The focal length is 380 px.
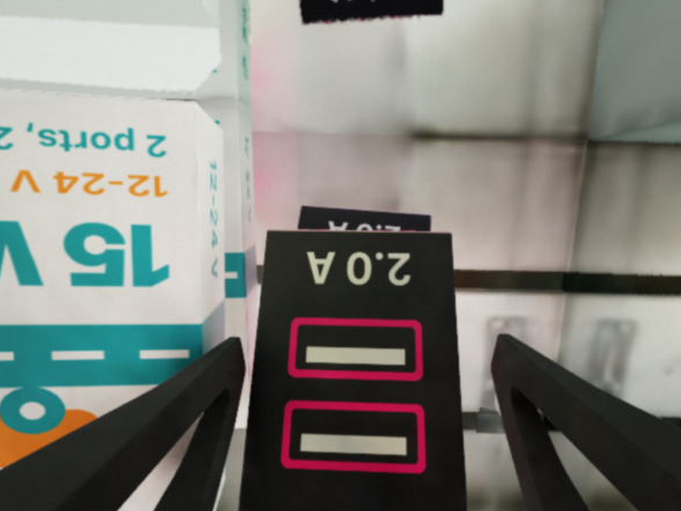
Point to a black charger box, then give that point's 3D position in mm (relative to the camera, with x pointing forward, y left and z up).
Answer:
(323, 428), at (108, 5, -50)

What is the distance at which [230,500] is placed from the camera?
26.9 centimetres

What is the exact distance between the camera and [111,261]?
96mm

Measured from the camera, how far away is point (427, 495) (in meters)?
0.10

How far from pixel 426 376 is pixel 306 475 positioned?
0.04 m

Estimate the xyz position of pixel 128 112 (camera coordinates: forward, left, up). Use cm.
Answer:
(9.3, 5.1, 3.5)

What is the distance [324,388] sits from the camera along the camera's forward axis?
4.39 inches

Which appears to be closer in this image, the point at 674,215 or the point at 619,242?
the point at 674,215

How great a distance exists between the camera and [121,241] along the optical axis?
0.313 ft

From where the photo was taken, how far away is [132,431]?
66mm

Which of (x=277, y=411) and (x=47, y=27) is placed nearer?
(x=47, y=27)

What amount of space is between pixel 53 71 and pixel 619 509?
302 mm

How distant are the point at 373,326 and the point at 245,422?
0.09 m

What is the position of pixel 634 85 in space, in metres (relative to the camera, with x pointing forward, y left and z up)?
(0.114, -0.091, 0.052)

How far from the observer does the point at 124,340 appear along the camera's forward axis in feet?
0.32

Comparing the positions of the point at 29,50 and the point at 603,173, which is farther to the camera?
the point at 603,173

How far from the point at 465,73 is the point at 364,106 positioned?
5.3 cm

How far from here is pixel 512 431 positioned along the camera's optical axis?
98 mm
